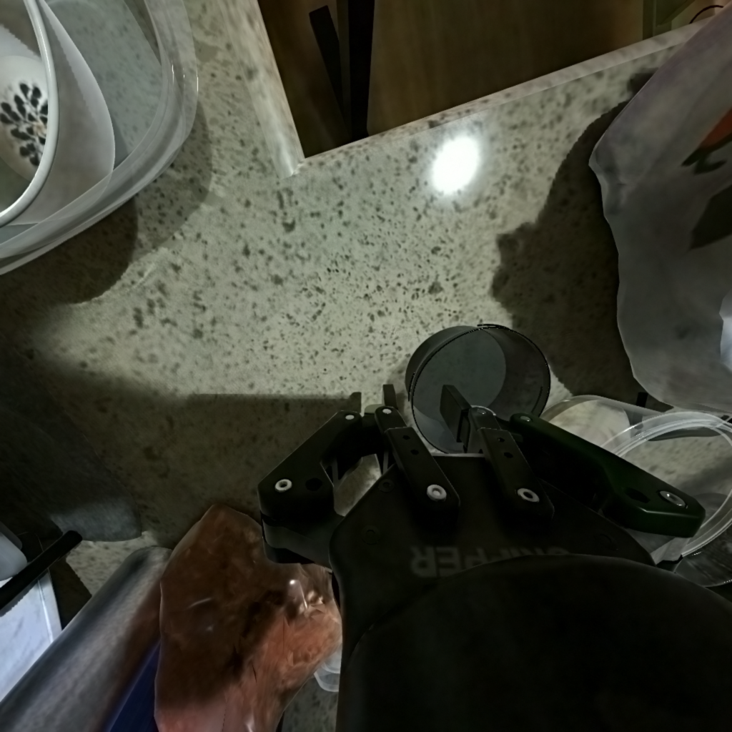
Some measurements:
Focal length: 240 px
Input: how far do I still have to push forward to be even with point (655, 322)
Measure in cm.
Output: That'd be 2.1 cm.
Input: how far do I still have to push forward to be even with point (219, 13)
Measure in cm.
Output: That'd be 4.5 cm.
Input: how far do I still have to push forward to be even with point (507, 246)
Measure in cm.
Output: That'd be 5.7 cm.
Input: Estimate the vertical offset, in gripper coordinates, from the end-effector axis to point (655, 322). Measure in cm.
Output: Shift 5.0 cm up.
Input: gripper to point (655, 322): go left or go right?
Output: For point (655, 322), it's right.
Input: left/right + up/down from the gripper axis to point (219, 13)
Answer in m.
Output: Move the gripper 0.125 m left and 0.230 m up.
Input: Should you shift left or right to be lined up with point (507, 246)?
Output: My answer: right.
